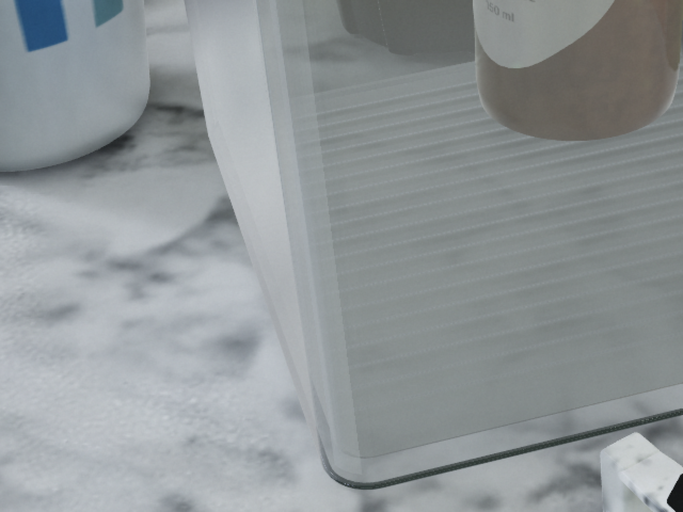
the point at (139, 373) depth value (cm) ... 30.4
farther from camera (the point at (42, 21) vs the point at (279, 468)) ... point at (42, 21)
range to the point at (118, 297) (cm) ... 32.7
